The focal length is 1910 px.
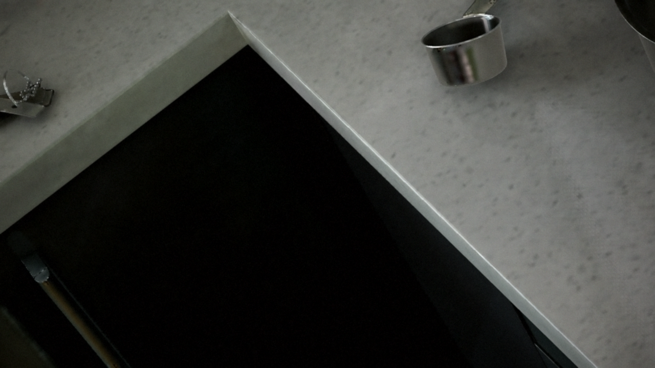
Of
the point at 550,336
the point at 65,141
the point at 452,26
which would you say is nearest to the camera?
the point at 550,336

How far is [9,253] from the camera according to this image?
1.447 meters

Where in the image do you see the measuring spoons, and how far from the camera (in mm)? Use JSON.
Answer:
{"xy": [33, 100], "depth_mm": 1429}

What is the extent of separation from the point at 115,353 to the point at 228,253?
126 millimetres

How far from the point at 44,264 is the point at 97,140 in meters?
0.107

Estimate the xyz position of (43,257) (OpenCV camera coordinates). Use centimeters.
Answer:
(-21.8, 5.6, 146.6)

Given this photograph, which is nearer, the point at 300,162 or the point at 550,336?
the point at 550,336

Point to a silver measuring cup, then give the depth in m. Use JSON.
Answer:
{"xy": [452, 63], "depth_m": 1.232}

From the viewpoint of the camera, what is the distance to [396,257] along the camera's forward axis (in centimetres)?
174.5

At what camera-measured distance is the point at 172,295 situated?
5.099 feet

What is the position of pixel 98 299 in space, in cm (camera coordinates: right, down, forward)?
(-18.2, 9.2, 151.6)

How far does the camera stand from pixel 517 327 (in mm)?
1376

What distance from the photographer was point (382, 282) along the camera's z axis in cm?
167.3

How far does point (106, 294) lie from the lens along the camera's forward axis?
1.518 metres

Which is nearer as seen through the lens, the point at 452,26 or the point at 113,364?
the point at 452,26

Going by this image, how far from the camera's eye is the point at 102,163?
1.449m

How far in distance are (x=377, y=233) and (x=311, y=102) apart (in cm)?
30.7

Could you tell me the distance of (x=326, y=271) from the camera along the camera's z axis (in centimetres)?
163.1

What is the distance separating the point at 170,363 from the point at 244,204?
0.156 meters
